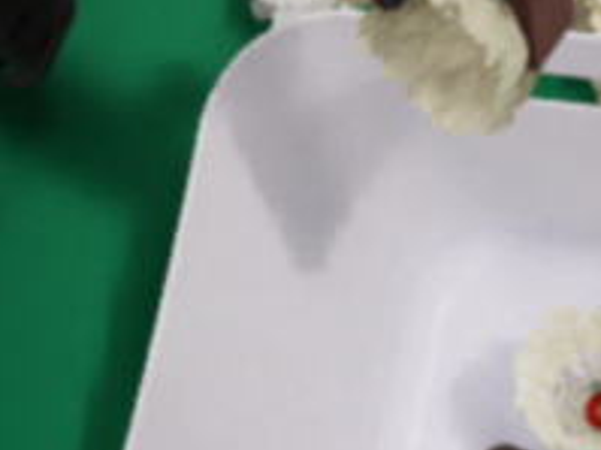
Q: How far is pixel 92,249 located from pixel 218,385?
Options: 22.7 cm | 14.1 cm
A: 22.7 cm
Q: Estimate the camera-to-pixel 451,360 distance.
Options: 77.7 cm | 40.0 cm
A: 77.7 cm
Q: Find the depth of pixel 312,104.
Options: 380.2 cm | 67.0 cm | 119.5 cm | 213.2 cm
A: 67.0 cm
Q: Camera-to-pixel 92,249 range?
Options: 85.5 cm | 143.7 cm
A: 85.5 cm
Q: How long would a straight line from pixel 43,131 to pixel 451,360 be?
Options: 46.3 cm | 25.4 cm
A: 25.4 cm
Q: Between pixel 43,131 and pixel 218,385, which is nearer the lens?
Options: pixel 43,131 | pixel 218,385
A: pixel 218,385
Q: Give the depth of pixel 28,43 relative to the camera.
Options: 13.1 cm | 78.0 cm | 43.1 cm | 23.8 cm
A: 78.0 cm
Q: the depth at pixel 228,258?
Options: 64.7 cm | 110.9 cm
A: 64.7 cm
